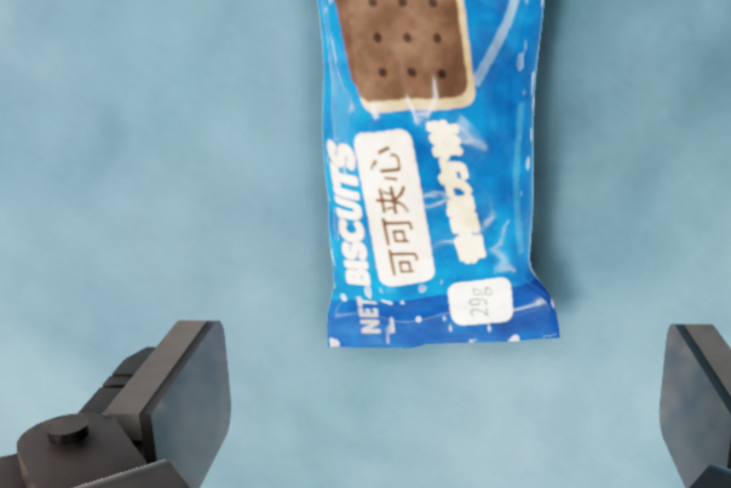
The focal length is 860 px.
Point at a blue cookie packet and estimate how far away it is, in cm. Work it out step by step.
Position in the image: (401, 219)
Edges: (323, 148), (533, 143)
Apparent span = sqrt((533 - 323)**2 + (148 - 143)**2) = 210 px
Real span ~ 5.0 cm
Distance from the camera = focal length * real span / apparent span = 860 * 5.0 / 210 = 20.5 cm
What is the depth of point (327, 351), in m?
0.244
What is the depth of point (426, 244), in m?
0.208
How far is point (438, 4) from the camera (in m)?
0.189
